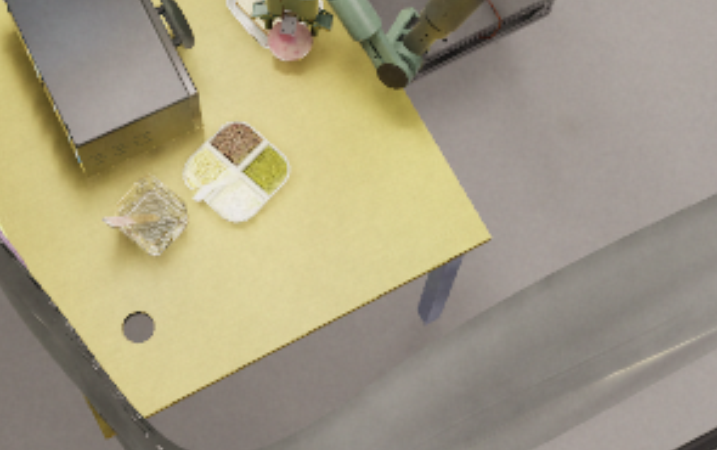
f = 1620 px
Measured from the camera, is the surface at 608,300 farther than the surface at 132,130? Reply YES or NO.
Answer:
NO
Guess how far the metal wire basket located at 176,222 is from the lens. [centimeters]
Answer:
about 303 cm
what's the gap in depth from the surface at 596,266 to the black toaster oven located at 83,8
[centimeters]
Answer:
about 107 cm
Tell me the distance between the surface at 132,130 and the metal wire basket located at 176,222. [centimeters]
Answer:
about 21 cm
